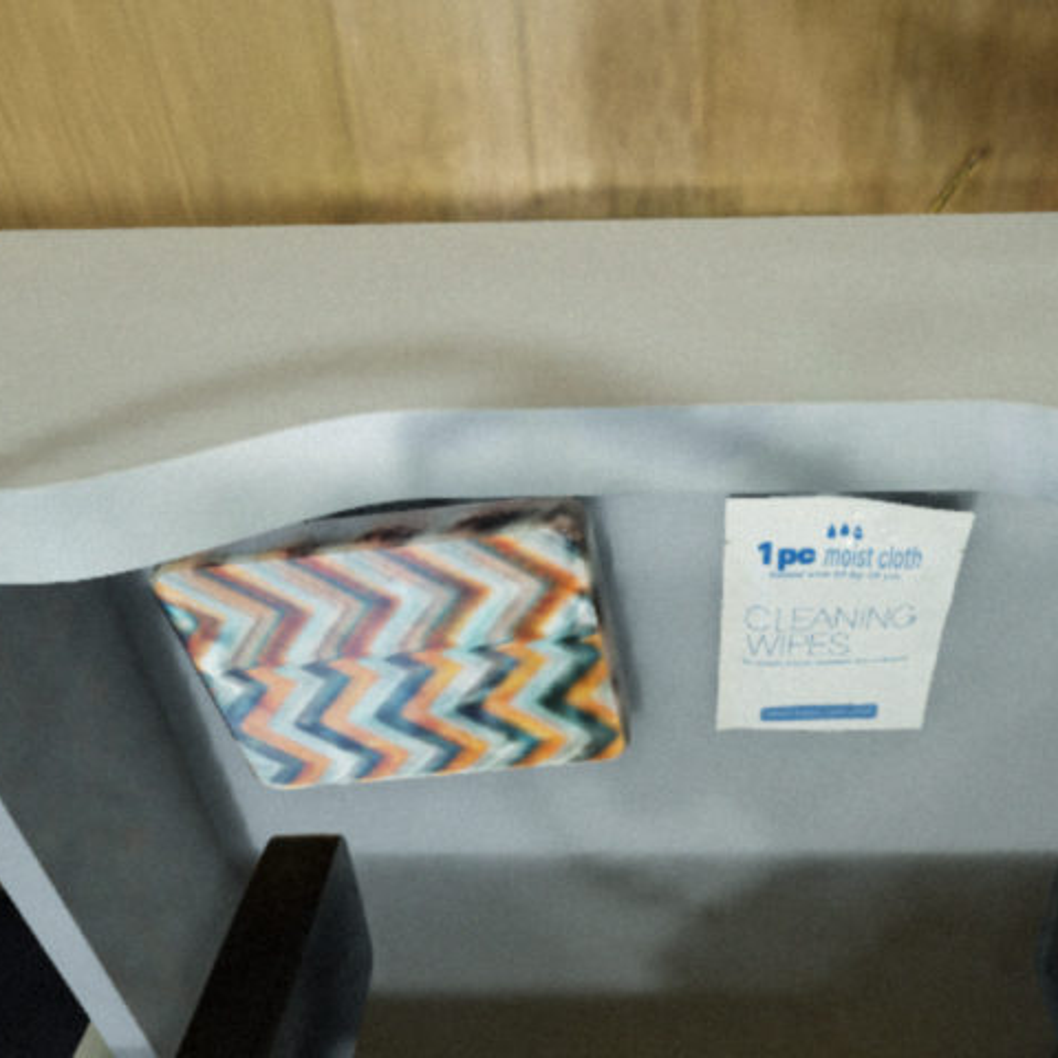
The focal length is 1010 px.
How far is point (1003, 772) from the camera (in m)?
0.301
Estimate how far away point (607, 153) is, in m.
0.785
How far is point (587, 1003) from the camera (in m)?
0.376
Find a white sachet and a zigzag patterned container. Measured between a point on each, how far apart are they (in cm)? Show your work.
White sachet: pixel (827, 583), depth ≈ 25.5 cm
Zigzag patterned container: pixel (461, 620), depth ≈ 24.5 cm
Gap across the image ≈ 9.1 cm
Depth gap = 25.5 − 24.5 = 1.0 cm
Total distance = √(gap across the image² + depth gap²) = √(9.1² + 1.0²) = 9.2 cm
